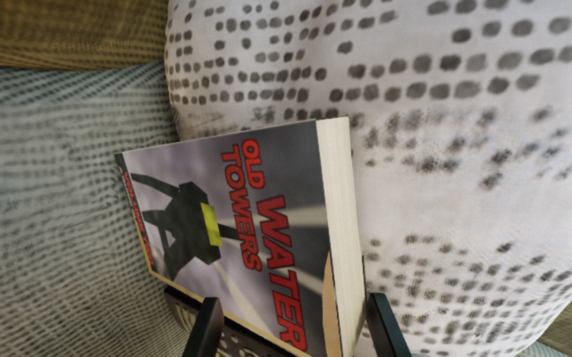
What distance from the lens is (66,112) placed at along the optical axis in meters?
0.156

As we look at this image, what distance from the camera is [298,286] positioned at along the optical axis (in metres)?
0.090

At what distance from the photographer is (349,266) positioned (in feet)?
0.304

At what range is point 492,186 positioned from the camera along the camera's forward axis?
79mm

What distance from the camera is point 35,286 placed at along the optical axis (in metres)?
0.136

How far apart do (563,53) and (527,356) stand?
0.422m

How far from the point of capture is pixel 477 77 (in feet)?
0.232

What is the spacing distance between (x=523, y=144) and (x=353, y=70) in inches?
2.44

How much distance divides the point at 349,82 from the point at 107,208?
0.618 ft

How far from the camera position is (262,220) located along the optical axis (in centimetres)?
9.1

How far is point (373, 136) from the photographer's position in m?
0.088

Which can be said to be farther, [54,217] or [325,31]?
[54,217]

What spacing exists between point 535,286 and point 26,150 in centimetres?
28.4

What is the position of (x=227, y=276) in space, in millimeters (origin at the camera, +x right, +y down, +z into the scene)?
(-32, 53, 119)

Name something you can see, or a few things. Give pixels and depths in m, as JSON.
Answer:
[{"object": "book", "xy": [199, 226], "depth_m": 0.121}]

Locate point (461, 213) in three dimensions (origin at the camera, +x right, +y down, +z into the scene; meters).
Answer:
(0.069, 0.014, 0.086)

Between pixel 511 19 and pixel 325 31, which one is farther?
pixel 325 31

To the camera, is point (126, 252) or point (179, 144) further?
point (126, 252)
